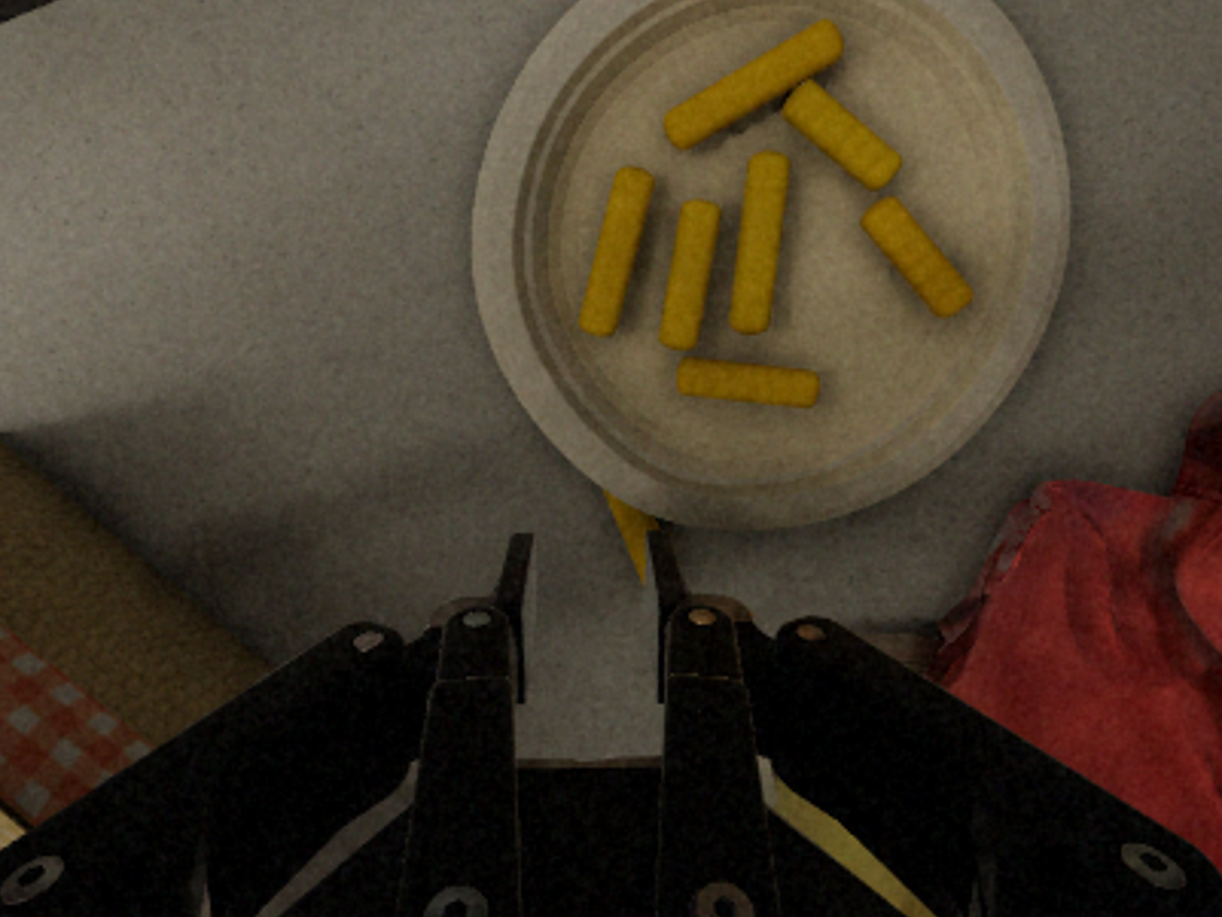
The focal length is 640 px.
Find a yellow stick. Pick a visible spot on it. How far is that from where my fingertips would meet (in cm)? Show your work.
Where the fingertips would meet: pixel (592, 570), depth ≈ 16.2 cm
Yellow stick: pixel (711, 120), depth ≈ 18.4 cm
Forward = object depth − fingertip depth = 18.4 − 16.2 = 2.2 cm
Right of the fingertips ≈ 3.4 cm
Down from the fingertips ≈ -12.2 cm
Total distance = √(forward² + right² + down²) = √(2.2² + 3.4² + (-12.2)²) = 12.9 cm
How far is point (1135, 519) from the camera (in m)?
0.211
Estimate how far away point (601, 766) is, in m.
0.086
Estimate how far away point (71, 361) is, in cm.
20.8
